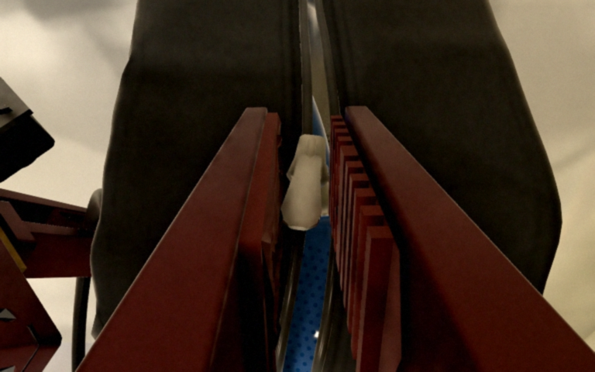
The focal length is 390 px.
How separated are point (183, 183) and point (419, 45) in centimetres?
6.4

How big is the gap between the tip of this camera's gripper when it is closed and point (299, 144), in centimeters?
1.3

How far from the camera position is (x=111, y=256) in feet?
0.251

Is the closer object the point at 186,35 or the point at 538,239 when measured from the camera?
the point at 538,239

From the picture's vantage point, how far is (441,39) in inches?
3.72

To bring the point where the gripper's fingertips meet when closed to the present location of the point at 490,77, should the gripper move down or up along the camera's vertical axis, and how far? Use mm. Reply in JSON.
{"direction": "up", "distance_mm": 20}

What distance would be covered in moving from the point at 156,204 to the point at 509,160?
0.242 feet

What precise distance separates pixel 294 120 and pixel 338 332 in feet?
0.160

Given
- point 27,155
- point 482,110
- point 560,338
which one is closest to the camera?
point 560,338

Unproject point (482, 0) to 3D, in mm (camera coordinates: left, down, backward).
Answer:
(-51, -52, -107)

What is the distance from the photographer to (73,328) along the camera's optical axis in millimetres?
191

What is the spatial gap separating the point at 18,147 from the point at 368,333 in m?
0.140

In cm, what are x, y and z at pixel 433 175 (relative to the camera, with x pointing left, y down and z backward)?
(-2.8, -0.2, -7.9)

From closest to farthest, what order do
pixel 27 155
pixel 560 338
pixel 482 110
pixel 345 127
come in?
pixel 560 338
pixel 345 127
pixel 482 110
pixel 27 155

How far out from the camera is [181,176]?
8.4 cm

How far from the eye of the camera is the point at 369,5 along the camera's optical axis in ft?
0.341

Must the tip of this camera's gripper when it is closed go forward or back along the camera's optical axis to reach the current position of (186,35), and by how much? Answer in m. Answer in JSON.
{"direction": "forward", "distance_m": 0.021}

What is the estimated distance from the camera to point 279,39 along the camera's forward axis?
4.03 inches

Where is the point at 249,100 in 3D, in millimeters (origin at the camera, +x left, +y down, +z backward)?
(11, -21, -93)

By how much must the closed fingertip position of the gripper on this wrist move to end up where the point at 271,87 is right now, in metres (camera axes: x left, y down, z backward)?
(0.008, -0.020, -0.019)

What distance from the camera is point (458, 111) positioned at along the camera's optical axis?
0.279ft

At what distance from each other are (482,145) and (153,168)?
7.0 cm

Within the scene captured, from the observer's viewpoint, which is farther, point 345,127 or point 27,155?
point 27,155

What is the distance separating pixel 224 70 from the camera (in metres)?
0.095

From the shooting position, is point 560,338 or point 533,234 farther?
point 533,234

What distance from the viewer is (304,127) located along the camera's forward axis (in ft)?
0.297

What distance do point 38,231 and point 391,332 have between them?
158 millimetres
